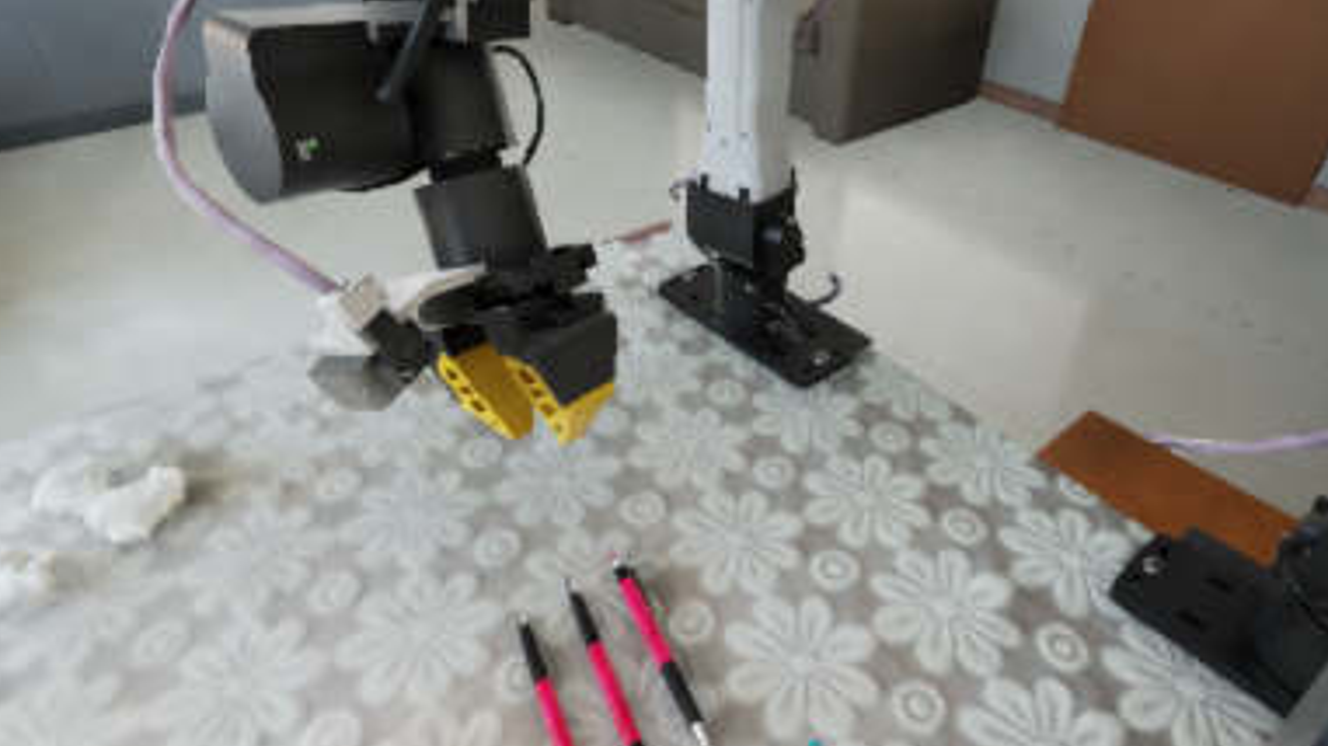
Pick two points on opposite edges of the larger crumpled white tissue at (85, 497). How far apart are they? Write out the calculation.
Actual size ≈ 10.4 cm
Edges: (35, 491), (177, 509)
Size in pixels = √((177 − 35)² + (509 − 491)²) = 143 px
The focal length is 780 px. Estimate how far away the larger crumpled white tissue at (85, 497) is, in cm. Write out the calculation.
Distance from the camera = focal length × actual size ÷ size in pixels = 780 × 10.4 ÷ 143 = 56.7 cm
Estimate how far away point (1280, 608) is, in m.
0.424
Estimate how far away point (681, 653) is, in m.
0.464
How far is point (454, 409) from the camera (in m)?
0.637
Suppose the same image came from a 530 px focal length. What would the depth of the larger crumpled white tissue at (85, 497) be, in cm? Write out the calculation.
Distance from the camera = focal length × actual size ÷ size in pixels = 530 × 10.4 ÷ 143 = 38.5 cm
